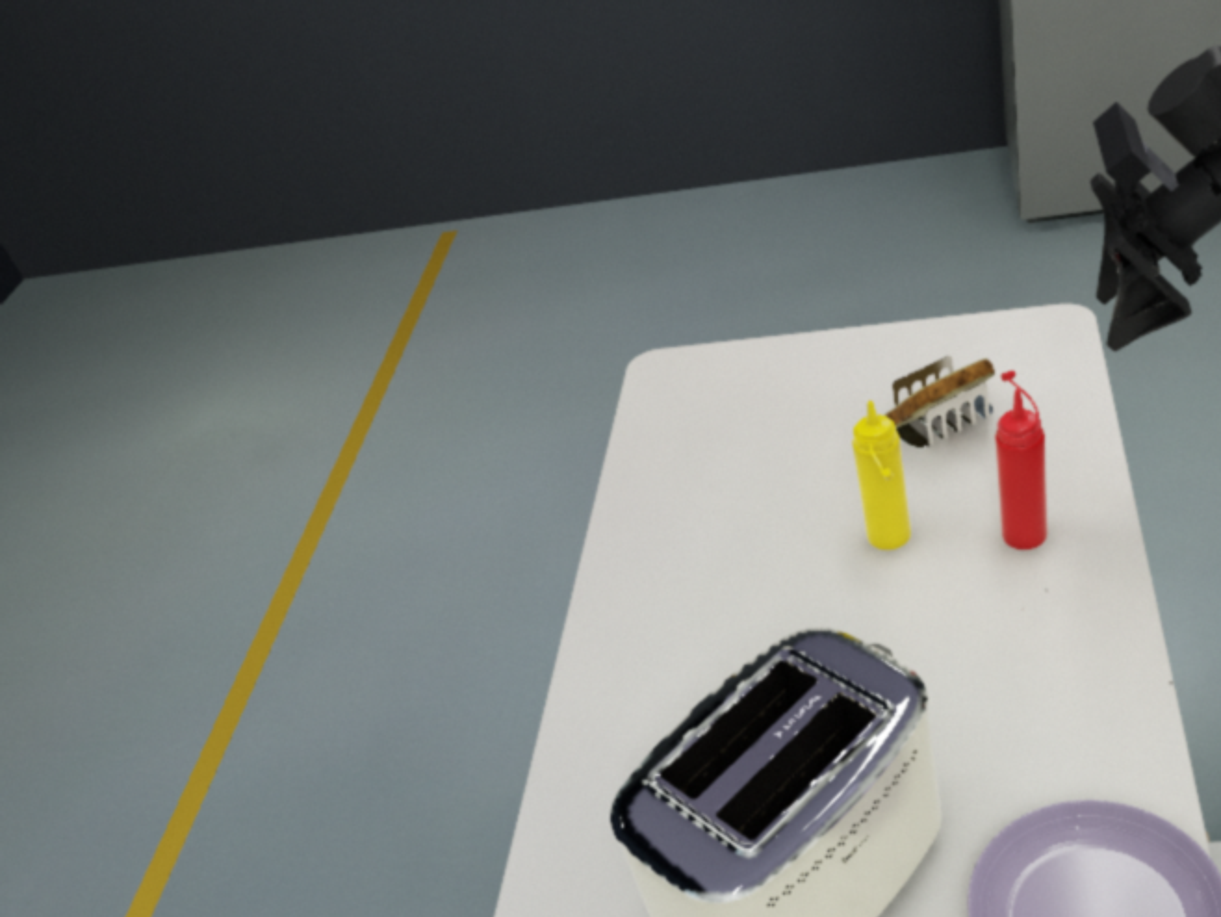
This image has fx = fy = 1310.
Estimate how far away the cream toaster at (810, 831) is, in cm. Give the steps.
True size: about 22.3 cm
Opposite edges: (690, 710), (886, 907)
Size in pixels = sqrt((886 - 690)^2 + (907 - 710)^2) = 278 px
Distance from the camera = focal length * true size / size in pixels = 1310 * 22.3 / 278 = 105.1 cm
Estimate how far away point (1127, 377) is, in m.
2.621
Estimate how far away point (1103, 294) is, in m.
1.227
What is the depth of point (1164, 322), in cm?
113.8
